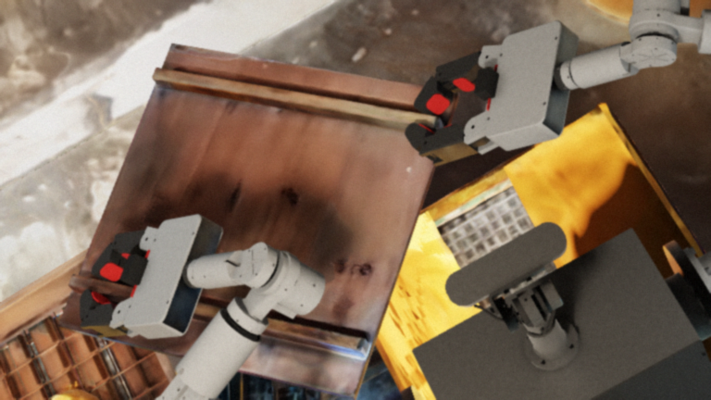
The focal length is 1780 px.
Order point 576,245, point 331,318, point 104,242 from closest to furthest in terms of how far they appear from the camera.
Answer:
point 331,318
point 104,242
point 576,245

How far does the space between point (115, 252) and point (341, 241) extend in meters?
0.355

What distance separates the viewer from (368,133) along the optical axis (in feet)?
9.141

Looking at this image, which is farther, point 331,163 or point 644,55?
point 331,163

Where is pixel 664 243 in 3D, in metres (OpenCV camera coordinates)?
(0.519, 0.072, 2.982)

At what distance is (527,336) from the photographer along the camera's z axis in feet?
7.195

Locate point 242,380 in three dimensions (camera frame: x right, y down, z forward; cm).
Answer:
(-18.6, 29.6, 291.9)

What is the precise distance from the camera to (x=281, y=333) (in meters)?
2.648

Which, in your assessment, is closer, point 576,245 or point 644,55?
point 644,55

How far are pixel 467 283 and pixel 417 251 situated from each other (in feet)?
3.432

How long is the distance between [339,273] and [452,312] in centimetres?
41.2

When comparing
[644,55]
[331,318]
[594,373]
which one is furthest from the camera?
[331,318]

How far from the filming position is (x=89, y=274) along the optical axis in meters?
2.823

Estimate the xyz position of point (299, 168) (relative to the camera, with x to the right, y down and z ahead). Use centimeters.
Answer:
(-8.8, -5.0, 279.6)

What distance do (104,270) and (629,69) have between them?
875mm

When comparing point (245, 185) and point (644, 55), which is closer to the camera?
point (644, 55)

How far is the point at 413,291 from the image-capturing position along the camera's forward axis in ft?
10.154

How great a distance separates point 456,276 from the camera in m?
2.085

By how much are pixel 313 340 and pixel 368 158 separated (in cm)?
31.6

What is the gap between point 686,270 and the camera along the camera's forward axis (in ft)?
7.167

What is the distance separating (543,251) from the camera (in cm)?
207.5

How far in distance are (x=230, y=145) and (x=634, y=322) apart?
905mm

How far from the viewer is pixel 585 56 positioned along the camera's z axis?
98.35 inches
